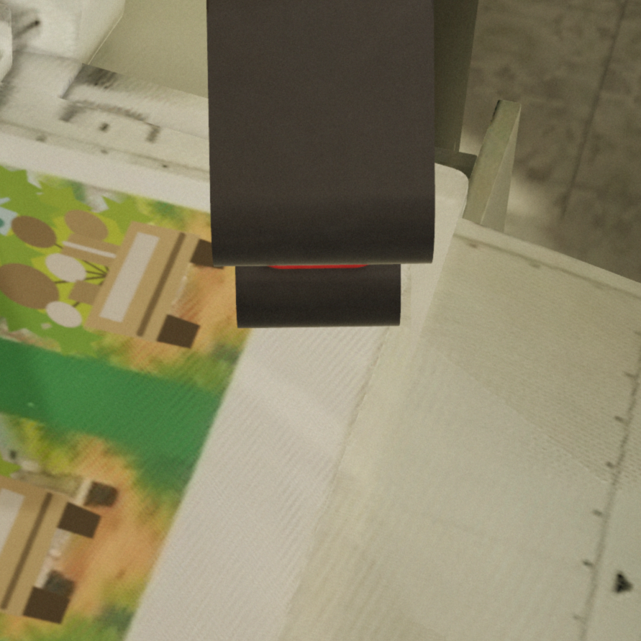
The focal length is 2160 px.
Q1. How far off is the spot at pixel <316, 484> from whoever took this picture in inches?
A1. 29.5

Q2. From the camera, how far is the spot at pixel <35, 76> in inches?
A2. 36.2

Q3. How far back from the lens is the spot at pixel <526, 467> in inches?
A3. 30.6

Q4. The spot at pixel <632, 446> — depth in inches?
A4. 31.4

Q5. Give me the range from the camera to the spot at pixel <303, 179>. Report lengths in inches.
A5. 14.2

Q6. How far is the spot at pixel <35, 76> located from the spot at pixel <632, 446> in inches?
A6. 12.1

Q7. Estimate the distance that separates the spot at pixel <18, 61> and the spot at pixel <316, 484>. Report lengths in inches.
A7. 11.0

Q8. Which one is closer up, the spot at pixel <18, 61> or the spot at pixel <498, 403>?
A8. spot at pixel <498, 403>

